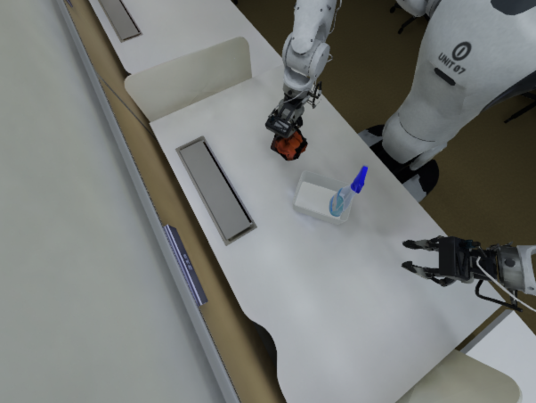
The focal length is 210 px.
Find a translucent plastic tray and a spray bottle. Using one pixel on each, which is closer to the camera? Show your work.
Translucent plastic tray: at (313, 201), depth ≈ 86.5 cm
Spray bottle: at (344, 198), depth ≈ 71.7 cm
Compare the depths: 71.7 < 86.5
Answer: spray bottle
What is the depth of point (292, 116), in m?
0.639
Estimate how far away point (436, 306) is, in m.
0.739
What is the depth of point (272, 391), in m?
0.649
